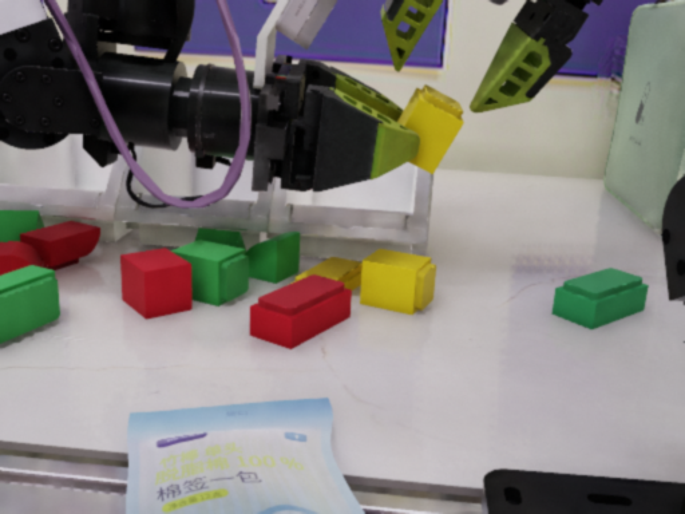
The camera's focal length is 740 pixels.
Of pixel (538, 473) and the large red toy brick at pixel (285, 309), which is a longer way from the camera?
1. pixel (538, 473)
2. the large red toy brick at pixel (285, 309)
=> 2
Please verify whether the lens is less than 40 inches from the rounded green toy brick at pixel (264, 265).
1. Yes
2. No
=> 1
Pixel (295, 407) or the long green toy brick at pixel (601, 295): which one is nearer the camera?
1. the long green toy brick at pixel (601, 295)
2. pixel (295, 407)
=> 2
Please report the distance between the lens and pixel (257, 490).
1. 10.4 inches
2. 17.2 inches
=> 1
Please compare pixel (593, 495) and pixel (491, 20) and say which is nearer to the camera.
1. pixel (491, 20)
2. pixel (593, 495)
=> 2
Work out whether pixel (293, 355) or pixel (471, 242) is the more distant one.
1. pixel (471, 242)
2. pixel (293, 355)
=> 1
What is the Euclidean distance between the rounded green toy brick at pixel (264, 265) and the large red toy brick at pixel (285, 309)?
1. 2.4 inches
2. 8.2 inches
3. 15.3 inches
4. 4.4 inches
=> 4
